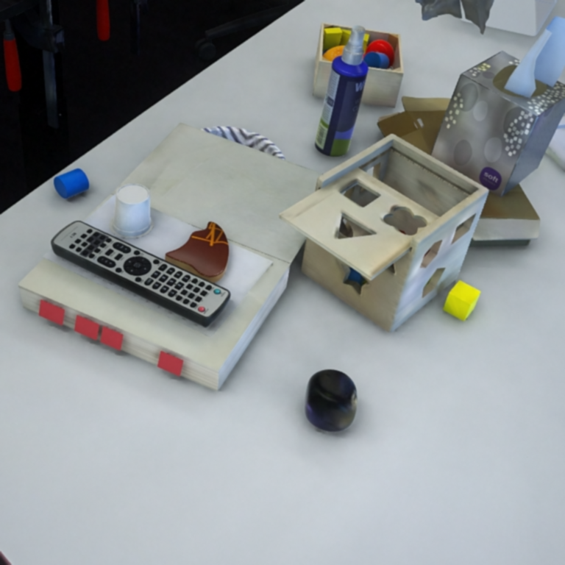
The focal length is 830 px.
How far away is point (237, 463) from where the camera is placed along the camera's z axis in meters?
0.803

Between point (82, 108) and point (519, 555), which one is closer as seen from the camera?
point (519, 555)

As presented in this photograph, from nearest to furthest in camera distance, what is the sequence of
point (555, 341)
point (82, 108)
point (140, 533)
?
point (140, 533) → point (555, 341) → point (82, 108)

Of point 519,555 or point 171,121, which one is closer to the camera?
point 519,555

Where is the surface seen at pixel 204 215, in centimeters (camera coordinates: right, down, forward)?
(-9.5, -8.1, 100.4)

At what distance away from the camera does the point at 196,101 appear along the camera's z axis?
49.51 inches

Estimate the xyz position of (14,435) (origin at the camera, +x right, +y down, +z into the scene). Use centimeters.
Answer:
(-25.6, 14.6, 79.4)

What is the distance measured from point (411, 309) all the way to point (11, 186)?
1562 millimetres

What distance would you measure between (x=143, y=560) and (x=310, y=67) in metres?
0.901

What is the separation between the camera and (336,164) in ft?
3.883

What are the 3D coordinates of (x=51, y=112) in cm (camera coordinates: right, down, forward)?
(-34.5, -25.4, 124.6)

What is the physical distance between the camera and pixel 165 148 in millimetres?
1092

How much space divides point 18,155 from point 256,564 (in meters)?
1.850

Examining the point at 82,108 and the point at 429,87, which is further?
the point at 82,108

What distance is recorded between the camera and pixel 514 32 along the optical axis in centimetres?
156.5

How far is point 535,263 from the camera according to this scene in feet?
3.542

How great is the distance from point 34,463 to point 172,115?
24.08 inches

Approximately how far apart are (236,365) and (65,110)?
2.516 ft

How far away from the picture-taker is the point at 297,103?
50.73 inches

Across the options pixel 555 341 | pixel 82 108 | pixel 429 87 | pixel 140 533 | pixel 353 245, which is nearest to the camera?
pixel 140 533

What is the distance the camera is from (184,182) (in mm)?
1045

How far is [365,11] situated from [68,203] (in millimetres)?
773

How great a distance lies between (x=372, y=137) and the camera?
4.089ft
